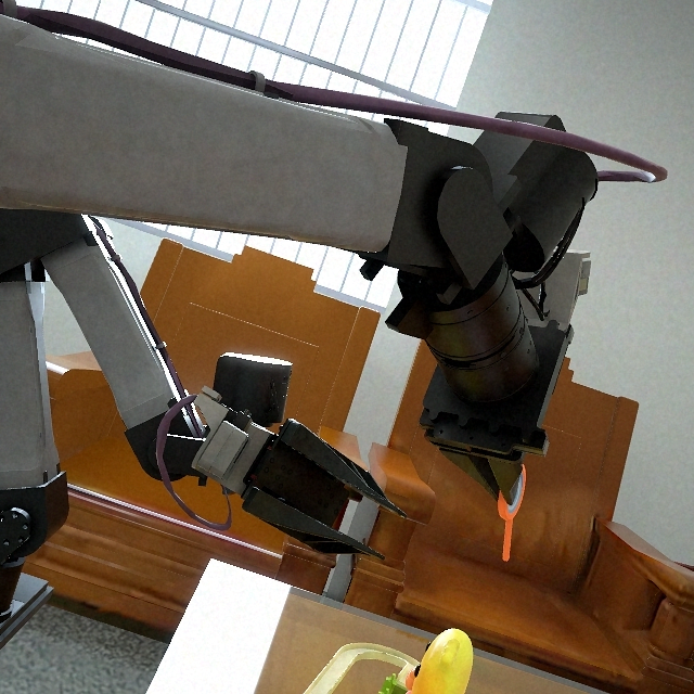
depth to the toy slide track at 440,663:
529 mm.
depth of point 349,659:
651 mm.
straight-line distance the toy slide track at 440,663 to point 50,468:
436 mm.
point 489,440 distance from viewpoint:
468 mm.
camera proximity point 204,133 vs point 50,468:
Point 204,133.
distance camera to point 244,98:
281 mm.
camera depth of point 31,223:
709 mm.
